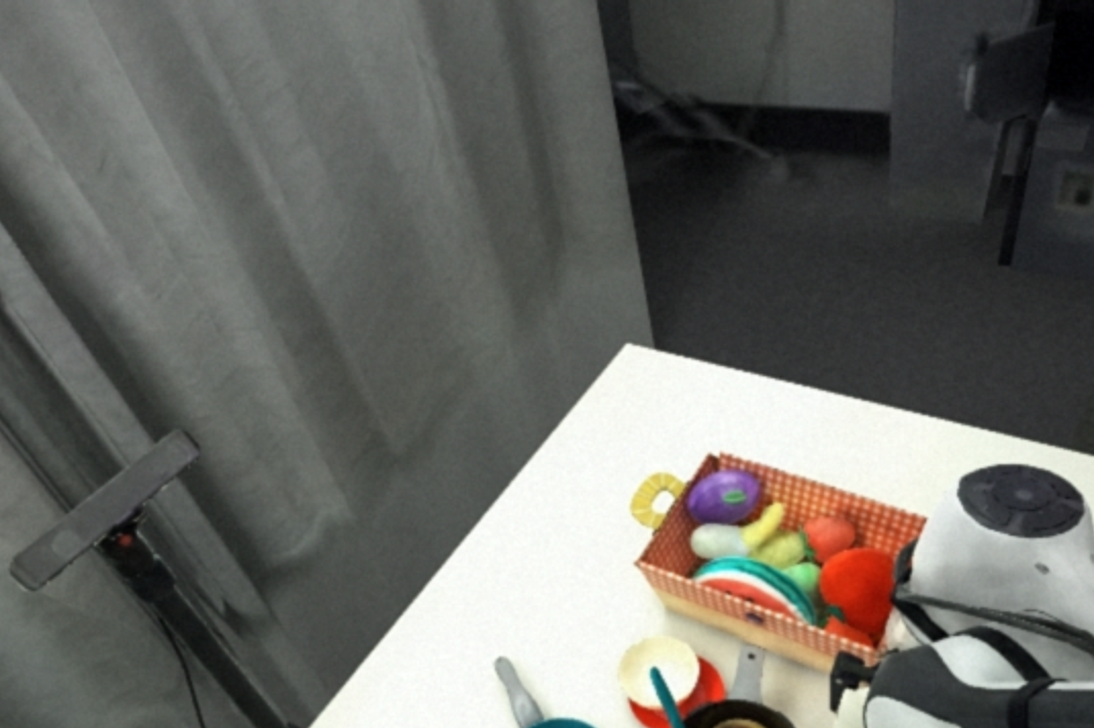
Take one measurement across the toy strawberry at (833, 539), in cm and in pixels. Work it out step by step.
Actual size ≈ 5.1 cm
Endpoints: (802, 539), (852, 539)
Size in the image = 852 − 802 = 50 px
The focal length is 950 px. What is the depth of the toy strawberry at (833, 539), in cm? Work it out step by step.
Distance = focal length × actual size / size in the image = 950 × 5.1 / 50 = 96.9 cm
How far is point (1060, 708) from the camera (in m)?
0.436
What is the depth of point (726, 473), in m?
1.029
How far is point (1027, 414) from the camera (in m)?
2.164
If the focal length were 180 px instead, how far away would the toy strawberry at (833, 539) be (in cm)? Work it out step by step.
Distance = focal length × actual size / size in the image = 180 × 5.1 / 50 = 18.4 cm
